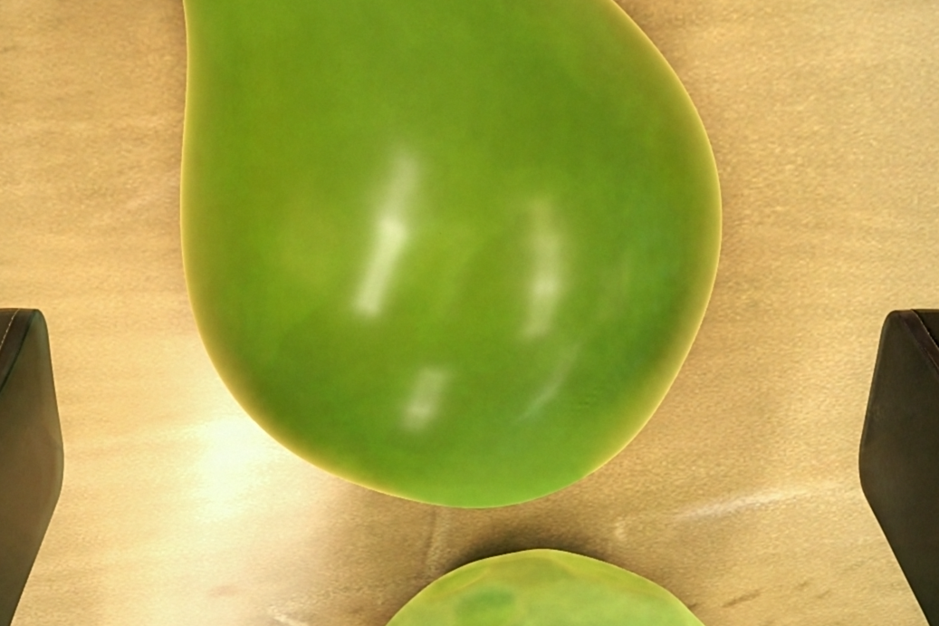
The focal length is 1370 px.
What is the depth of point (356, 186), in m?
0.137
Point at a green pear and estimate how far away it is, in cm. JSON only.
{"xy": [455, 189], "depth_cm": 13.5}
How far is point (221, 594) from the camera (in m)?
0.238
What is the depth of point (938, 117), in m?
0.196
